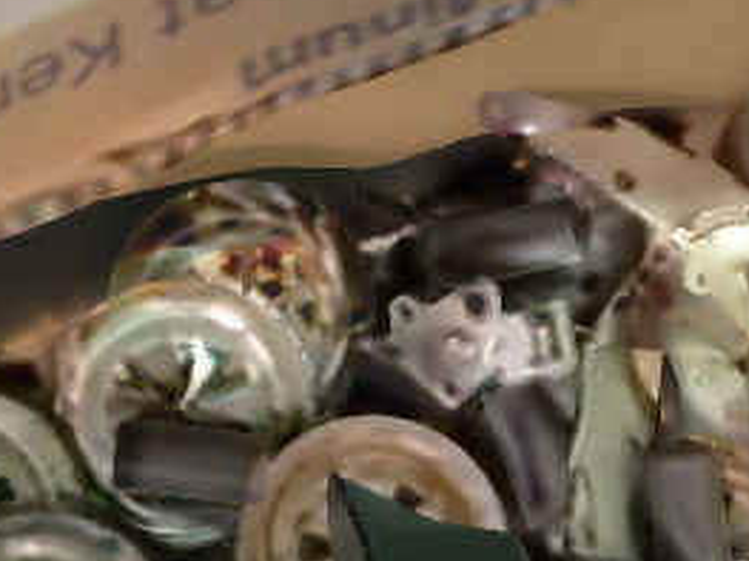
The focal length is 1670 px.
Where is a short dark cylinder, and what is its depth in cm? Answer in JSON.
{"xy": [206, 471], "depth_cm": 22.3}
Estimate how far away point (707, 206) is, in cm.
24.1
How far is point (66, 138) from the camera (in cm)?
16.9
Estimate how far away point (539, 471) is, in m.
0.23
